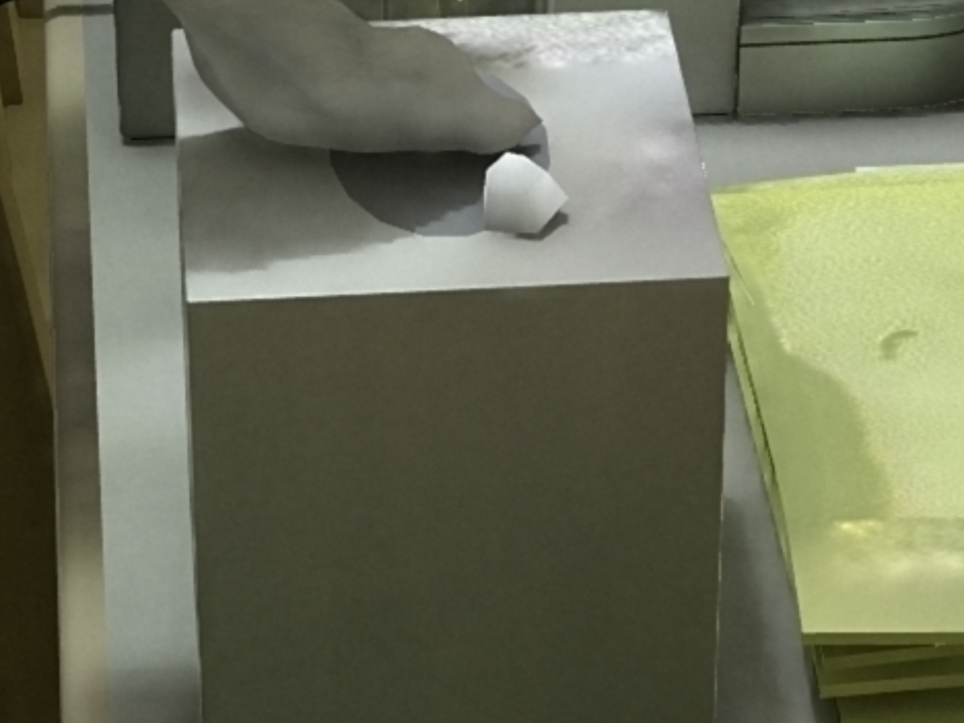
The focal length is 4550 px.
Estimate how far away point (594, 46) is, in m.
1.02
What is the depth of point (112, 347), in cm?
114.0
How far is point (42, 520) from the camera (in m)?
1.46
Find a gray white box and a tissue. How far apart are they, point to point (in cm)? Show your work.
Gray white box: pixel (415, 606), depth ~ 97.4 cm
Tissue: pixel (314, 81), depth ~ 94.7 cm
Offset in the image plane ~ 11.5 cm
Depth offset = 97.4 - 94.7 = 2.7 cm
Distance = sqrt(offset in the image plane**2 + depth offset**2) = sqrt(11.5**2 + 2.7**2) = 11.8 cm
